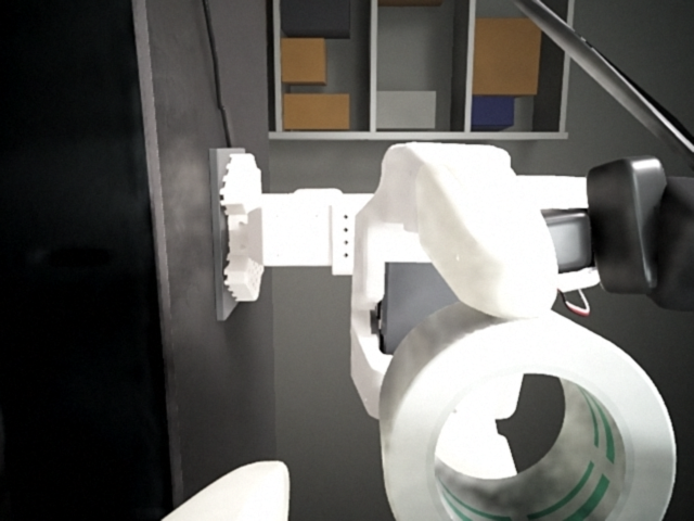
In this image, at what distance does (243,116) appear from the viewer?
0.504 meters

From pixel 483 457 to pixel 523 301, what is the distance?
5.2cm

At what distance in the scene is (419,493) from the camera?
8.0 cm

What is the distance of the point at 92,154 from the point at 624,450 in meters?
0.125

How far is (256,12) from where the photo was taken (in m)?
0.571

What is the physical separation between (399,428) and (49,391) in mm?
112

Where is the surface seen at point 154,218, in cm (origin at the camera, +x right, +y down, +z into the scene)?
(-4.7, -1.0, 14.2)

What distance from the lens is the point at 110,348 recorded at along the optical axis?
0.487 feet

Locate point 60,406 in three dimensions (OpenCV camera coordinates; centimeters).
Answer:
(-7.6, 3.8, 15.1)

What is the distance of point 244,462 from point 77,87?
1.453 ft

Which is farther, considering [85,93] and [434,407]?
[85,93]

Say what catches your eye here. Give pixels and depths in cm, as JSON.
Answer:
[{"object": "white tape roll", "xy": [628, 469], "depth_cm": 7.9}]

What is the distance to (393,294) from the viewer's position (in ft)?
0.492

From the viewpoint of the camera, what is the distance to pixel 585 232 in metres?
0.179

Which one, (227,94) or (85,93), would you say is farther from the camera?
(227,94)

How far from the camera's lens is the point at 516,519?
0.295 feet

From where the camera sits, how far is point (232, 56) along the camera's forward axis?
45.8cm

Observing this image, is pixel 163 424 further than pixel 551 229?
No
